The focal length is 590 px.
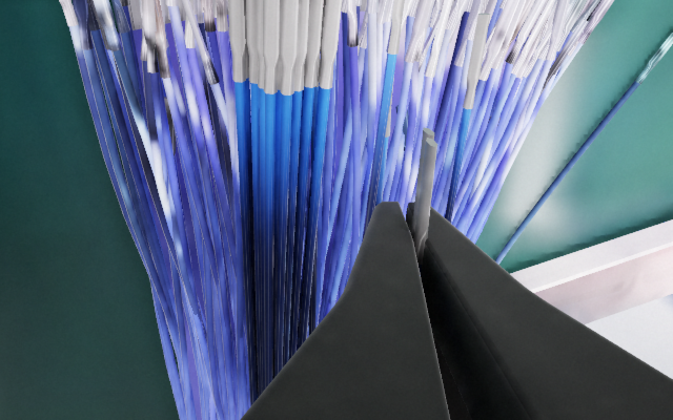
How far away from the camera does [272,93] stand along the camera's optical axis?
3.38 inches

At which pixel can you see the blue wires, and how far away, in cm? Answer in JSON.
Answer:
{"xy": [537, 92], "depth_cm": 12.4}

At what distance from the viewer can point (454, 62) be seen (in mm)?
110

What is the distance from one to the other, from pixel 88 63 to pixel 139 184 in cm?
2.7

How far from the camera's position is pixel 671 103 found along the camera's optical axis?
0.510 ft

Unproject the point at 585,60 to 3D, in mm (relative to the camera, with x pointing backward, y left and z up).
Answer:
(-138, -59, 35)

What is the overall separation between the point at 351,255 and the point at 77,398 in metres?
0.084

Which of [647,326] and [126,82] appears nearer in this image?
[126,82]

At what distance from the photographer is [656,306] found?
183 mm

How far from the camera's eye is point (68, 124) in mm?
109

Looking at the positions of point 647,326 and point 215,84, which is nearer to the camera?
point 215,84

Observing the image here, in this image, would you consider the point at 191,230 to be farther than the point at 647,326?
No

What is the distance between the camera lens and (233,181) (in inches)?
4.32

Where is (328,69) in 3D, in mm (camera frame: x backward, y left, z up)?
(-87, 1, 21)

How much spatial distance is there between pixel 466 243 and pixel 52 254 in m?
0.093

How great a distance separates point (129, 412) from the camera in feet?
0.519

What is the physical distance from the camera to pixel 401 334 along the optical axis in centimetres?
4.8

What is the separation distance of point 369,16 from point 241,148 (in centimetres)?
3.0
